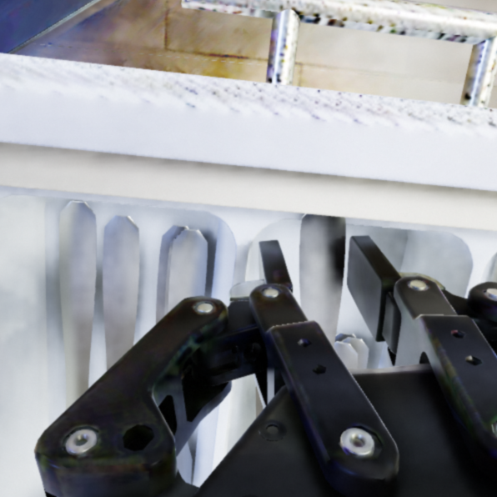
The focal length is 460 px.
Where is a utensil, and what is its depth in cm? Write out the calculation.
Position in the image: (123, 319)
Edges: (103, 293), (138, 293)
Apparent size = 138 - 103 = 35 px
Actual size ~ 1.7 cm
Depth = focal length * actual size / apparent size = 460 * 1.7 / 35 = 22.3 cm
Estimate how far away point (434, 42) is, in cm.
89.9
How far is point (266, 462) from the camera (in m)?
0.078
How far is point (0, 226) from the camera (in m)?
0.179
